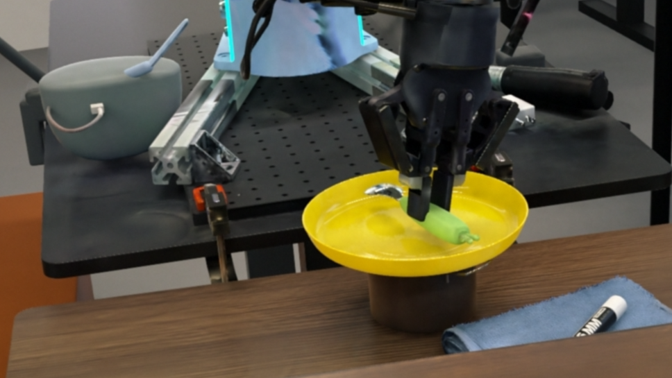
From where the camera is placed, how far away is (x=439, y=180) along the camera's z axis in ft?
3.465

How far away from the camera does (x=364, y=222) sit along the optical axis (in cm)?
110.3

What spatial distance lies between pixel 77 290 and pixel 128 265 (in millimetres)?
937

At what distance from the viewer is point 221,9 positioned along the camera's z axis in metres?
1.521

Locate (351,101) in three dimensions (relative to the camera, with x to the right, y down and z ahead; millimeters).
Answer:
(17, -98, 1479)

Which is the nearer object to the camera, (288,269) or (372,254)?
(372,254)

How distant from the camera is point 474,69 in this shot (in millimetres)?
1004

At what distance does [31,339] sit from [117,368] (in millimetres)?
100

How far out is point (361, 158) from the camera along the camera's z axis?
1318 millimetres

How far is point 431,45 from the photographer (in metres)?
0.991

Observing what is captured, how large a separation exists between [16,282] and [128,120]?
0.846m

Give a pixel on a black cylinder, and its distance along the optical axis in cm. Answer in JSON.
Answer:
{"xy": [510, 83], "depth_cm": 146.8}

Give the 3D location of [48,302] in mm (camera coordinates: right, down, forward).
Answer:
(-446, 177, 2046)

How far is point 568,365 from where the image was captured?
766 millimetres

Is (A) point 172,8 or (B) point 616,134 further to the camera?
(A) point 172,8

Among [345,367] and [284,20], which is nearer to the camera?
[345,367]

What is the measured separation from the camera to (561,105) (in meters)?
1.433

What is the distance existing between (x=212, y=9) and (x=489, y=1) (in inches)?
39.29
